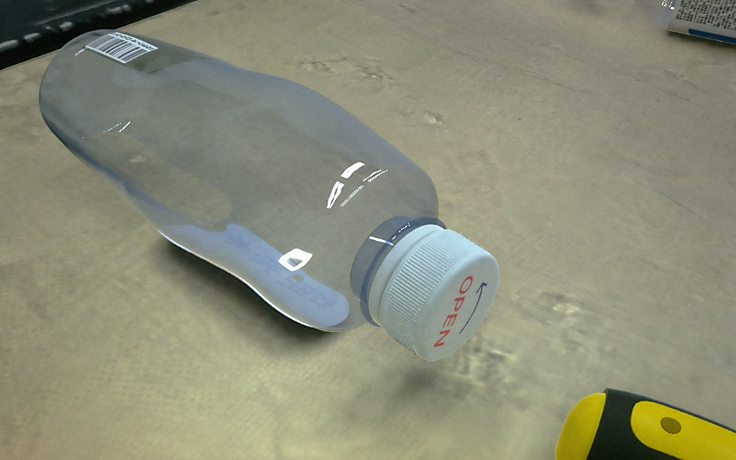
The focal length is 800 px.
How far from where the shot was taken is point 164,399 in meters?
0.20

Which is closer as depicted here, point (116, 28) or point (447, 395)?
point (447, 395)

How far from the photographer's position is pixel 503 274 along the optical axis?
265 mm

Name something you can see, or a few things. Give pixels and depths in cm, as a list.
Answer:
- clear plastic bottle [241,187]: 20.9 cm

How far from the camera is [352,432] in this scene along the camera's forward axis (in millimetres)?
202

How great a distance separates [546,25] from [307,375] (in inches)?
13.10

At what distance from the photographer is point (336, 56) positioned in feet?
1.33

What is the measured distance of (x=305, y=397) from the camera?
0.690 ft

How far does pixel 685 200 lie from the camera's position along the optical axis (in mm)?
320

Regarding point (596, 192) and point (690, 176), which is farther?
point (690, 176)

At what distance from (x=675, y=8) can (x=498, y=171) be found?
8.92 inches

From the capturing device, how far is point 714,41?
49.0cm

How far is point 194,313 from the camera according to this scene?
0.764 feet

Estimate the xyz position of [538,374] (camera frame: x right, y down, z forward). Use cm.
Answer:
(4.8, 4.1, 22.7)

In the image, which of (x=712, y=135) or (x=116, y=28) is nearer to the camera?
(x=712, y=135)

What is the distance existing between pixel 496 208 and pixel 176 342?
13.3 centimetres

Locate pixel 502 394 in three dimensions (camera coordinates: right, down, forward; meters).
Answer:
(0.037, 0.045, 0.219)

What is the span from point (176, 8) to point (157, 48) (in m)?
0.19
